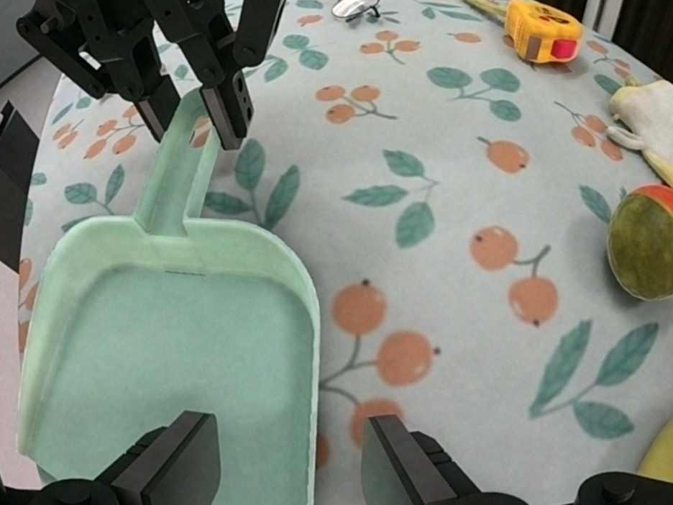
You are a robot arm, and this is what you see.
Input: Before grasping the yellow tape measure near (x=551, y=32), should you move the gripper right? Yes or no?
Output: yes
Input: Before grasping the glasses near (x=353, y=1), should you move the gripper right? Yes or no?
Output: yes
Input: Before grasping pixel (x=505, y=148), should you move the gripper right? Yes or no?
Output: yes
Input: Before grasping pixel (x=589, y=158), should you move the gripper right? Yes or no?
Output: yes
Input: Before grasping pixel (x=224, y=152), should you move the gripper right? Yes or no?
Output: no
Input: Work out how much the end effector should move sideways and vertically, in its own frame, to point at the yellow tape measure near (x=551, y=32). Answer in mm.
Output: You'd move 189 mm to the right and 213 mm up.
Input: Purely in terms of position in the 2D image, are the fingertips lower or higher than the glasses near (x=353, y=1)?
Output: The fingertips are lower in the 2D image.
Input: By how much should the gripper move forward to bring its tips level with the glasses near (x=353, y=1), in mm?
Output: Looks like 172 mm.
